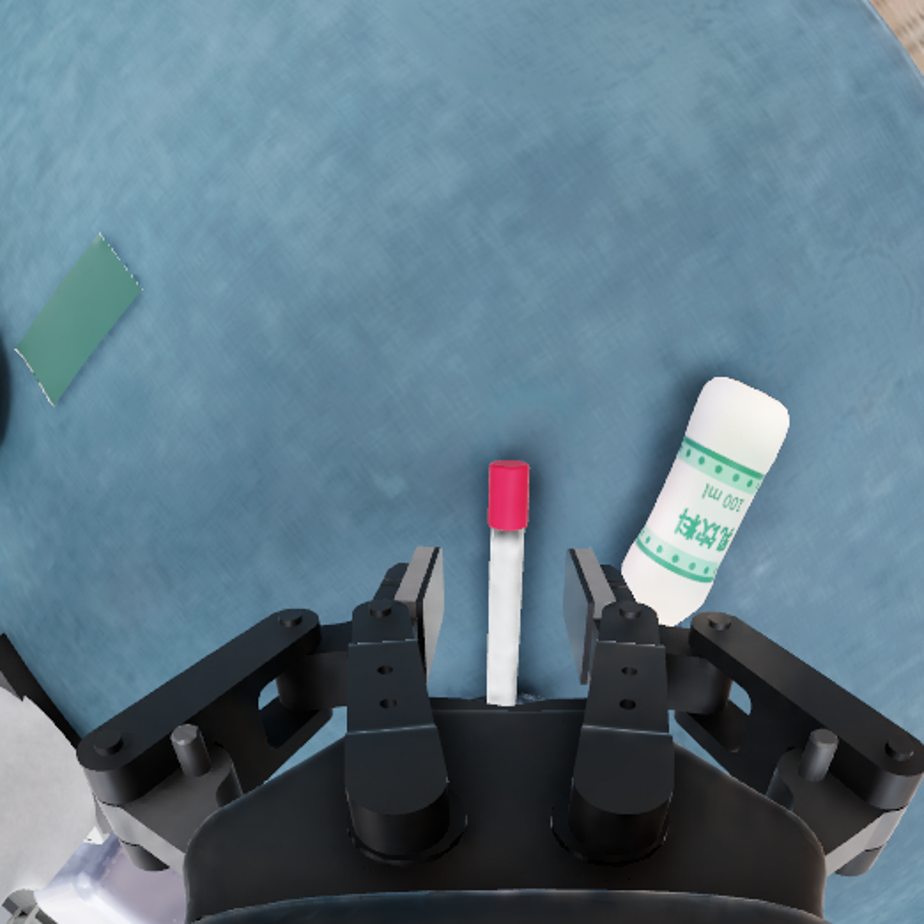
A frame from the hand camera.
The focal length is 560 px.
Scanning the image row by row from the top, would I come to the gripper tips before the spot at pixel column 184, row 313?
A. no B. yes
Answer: A
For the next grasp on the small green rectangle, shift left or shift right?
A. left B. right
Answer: A
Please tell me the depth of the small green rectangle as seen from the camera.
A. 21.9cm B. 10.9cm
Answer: A
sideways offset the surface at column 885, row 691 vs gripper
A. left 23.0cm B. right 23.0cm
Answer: B
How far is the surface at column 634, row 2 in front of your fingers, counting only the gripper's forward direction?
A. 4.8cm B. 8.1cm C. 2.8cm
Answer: B
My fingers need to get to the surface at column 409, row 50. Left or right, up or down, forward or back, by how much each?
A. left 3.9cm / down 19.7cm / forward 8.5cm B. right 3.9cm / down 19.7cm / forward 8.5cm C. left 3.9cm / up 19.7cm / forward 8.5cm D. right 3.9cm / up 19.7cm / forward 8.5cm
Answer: C
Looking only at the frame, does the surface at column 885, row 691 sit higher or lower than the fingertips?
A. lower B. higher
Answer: A
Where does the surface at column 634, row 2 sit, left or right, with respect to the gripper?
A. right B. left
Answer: A
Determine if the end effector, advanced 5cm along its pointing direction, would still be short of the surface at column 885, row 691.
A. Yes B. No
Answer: A
